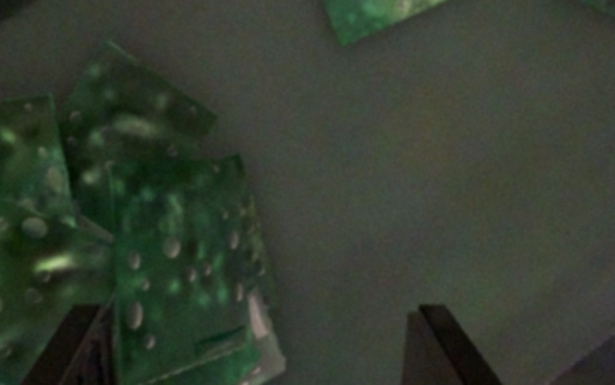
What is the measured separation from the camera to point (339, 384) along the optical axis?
0.261m

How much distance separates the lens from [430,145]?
241mm

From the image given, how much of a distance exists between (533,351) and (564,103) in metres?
0.139

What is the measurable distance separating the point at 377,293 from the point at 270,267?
5.9 centimetres

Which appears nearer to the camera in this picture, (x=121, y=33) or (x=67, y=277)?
(x=67, y=277)

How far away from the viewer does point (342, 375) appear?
0.856 feet

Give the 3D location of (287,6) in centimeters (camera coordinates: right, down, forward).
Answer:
(-1.0, -8.9, 20.4)

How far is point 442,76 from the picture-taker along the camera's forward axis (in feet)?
0.767

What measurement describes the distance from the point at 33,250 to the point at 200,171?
6.8 cm

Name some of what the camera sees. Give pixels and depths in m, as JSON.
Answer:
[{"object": "green circuit board", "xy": [153, 232], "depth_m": 0.170}]

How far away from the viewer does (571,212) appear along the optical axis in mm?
273

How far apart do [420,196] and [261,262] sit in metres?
0.089

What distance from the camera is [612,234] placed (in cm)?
28.4

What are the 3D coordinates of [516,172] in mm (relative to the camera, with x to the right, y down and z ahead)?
(108, -13, 258)

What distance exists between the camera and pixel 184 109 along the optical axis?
0.584 ft

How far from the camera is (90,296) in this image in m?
0.167
